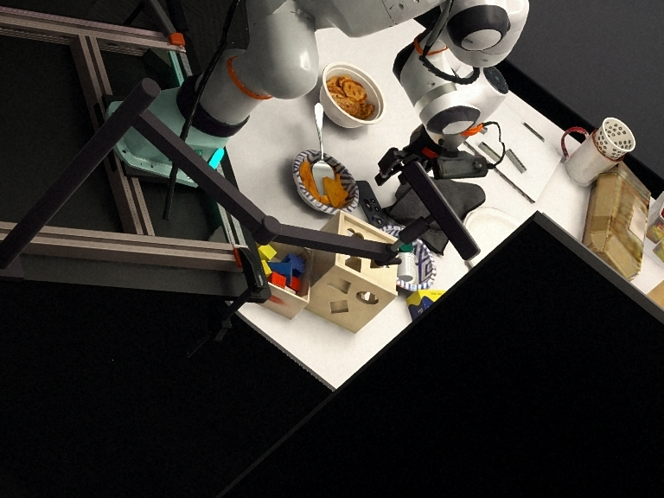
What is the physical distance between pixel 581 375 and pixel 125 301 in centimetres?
261.2

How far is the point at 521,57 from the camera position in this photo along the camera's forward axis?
6363mm

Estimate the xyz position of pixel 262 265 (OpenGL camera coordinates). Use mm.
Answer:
(-125, -30, -4175)

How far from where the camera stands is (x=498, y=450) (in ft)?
9.068

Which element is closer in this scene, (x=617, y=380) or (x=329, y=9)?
(x=617, y=380)

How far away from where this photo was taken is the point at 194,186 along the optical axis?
13.521 ft

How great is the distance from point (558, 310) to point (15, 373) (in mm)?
2438

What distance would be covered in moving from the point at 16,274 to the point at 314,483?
106.7 centimetres

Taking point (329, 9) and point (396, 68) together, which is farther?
point (396, 68)

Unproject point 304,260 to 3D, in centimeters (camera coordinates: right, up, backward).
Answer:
(-5.1, -2.2, -432.5)

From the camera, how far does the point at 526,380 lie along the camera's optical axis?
105.66 inches

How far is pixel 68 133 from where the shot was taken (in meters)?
4.075

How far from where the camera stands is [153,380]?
5.074 m

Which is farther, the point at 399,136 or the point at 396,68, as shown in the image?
the point at 399,136

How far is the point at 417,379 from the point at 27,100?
1.527 meters

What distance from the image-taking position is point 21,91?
406.4 centimetres

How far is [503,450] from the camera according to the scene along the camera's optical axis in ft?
9.060
